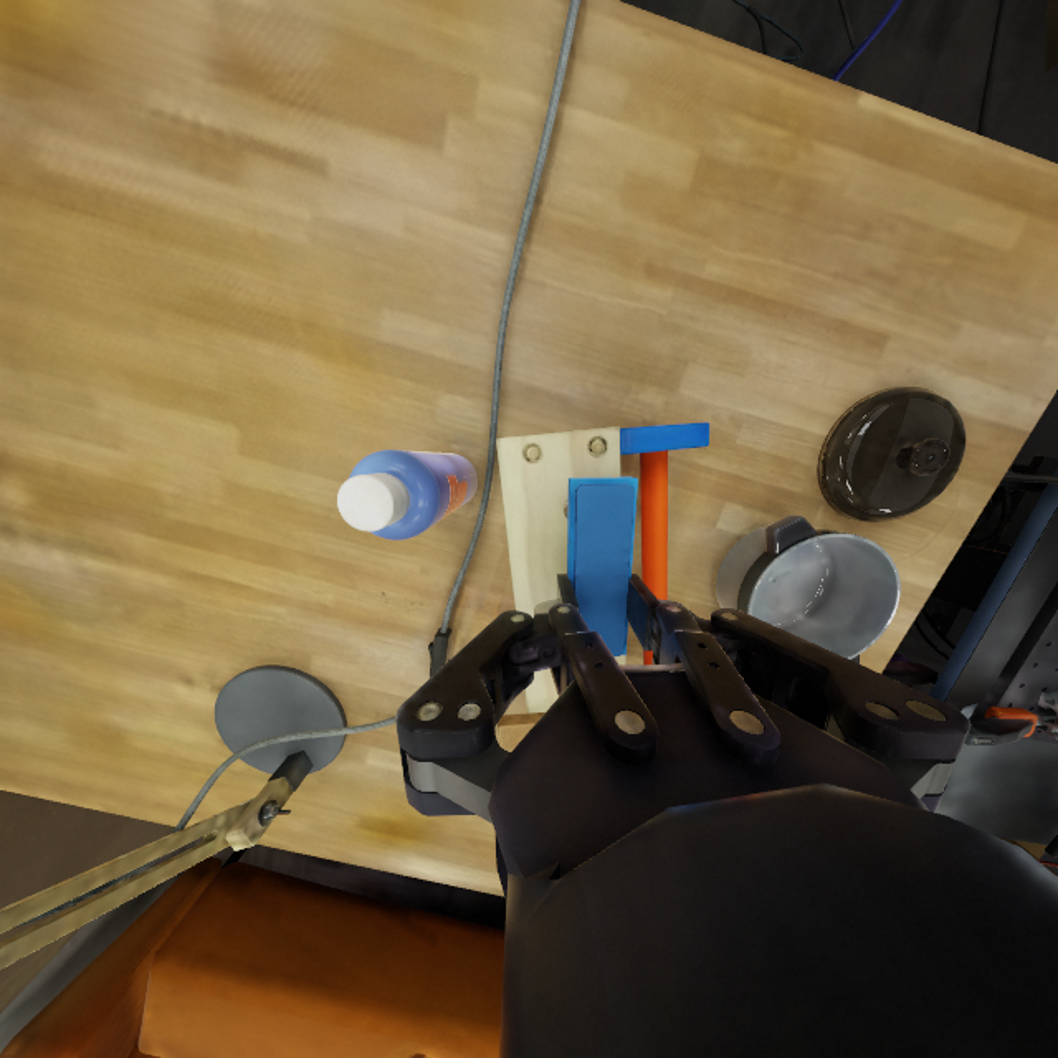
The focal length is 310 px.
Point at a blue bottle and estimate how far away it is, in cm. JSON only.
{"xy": [422, 470], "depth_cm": 16.4}
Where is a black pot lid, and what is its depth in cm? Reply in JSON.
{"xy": [895, 430], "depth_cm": 27.0}
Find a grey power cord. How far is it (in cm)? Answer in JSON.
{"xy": [442, 653], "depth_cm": 32.1}
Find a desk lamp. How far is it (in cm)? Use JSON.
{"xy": [243, 832], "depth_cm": 28.7}
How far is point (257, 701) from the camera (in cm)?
35.0
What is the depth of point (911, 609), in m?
0.326
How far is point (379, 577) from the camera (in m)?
0.324
